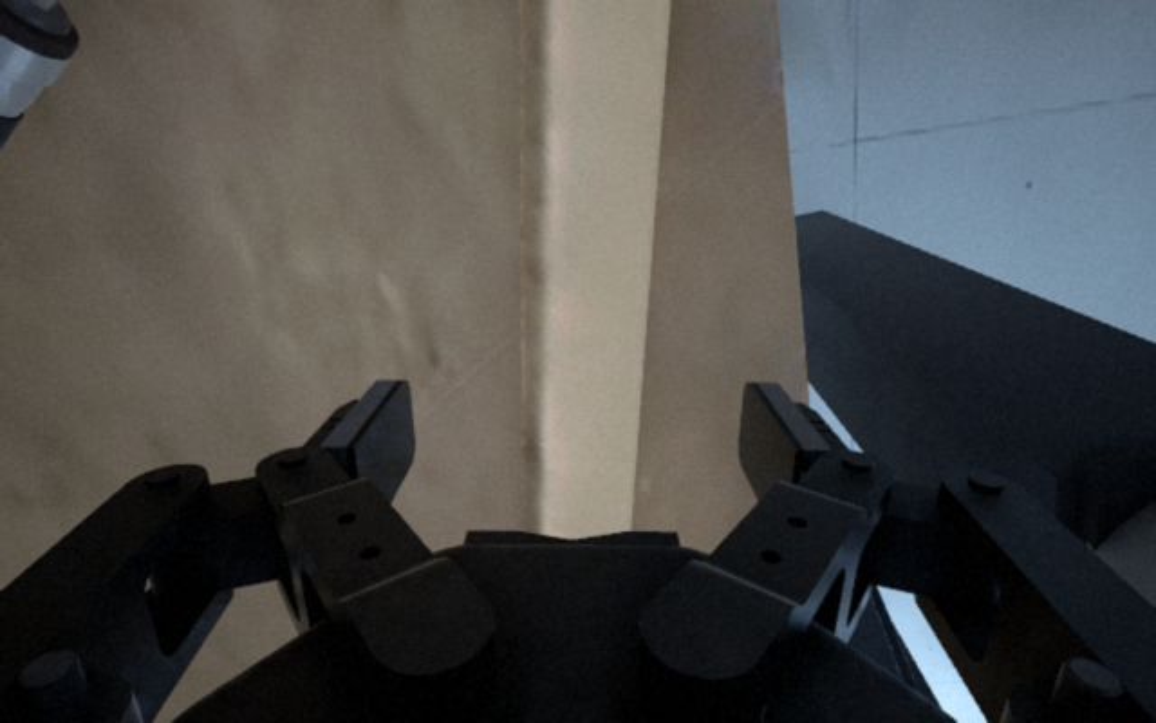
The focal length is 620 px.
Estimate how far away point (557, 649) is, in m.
0.069
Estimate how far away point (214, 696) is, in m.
0.063
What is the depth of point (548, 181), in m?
0.252
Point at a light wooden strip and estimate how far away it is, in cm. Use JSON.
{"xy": [620, 44], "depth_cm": 23.3}
